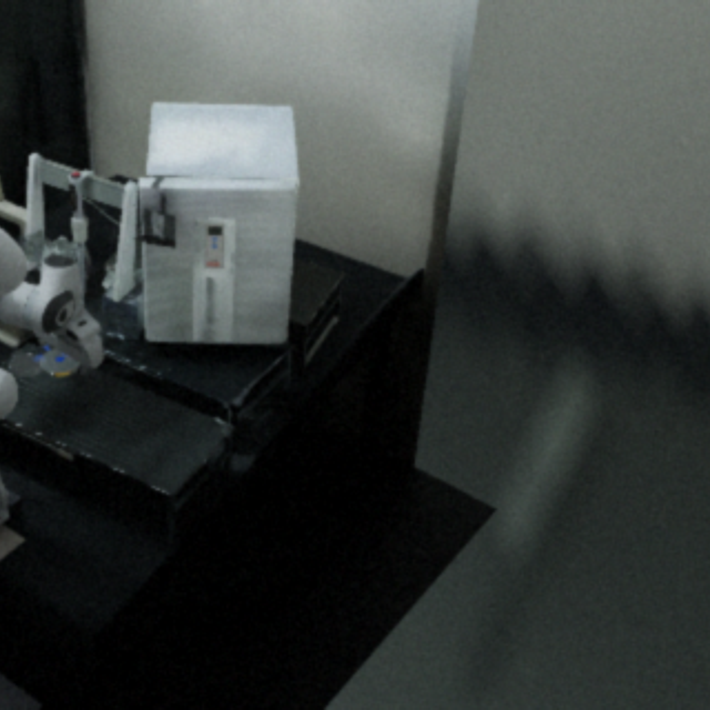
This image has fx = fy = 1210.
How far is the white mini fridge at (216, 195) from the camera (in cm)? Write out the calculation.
Actual size ≈ 57.8 cm
Edges: (213, 345), (218, 104)
Apparent size = √((218 - 213)² + (345 - 104)²) = 241 px
Depth = focal length · actual size / apparent size = 1210 · 57.8 / 241 = 290.2 cm
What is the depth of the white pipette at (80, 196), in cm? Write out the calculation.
Actual size ≈ 16.9 cm
Edges: (80, 171), (80, 241)
Apparent size = 241 - 171 = 70 px
Depth = focal length · actual size / apparent size = 1210 · 16.9 / 70 = 292.1 cm
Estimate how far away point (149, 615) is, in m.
3.423
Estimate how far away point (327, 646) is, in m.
3.357
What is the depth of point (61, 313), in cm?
259.9
